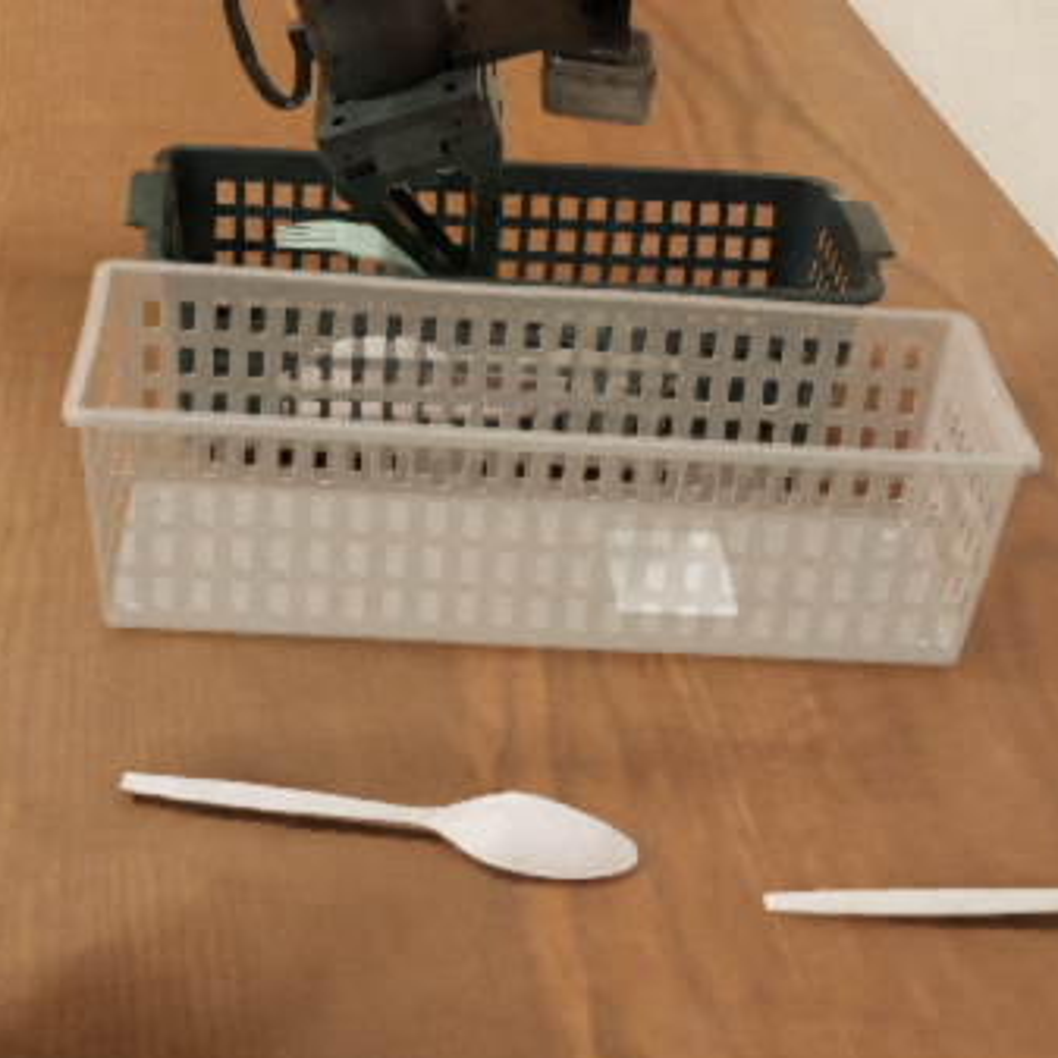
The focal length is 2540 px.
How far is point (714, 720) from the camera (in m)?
0.890
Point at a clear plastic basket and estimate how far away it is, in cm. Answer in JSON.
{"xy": [554, 544], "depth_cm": 89.2}
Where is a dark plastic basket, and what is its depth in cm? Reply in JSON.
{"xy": [152, 205], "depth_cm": 100.7}
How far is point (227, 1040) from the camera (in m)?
0.731
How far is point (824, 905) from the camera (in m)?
0.799
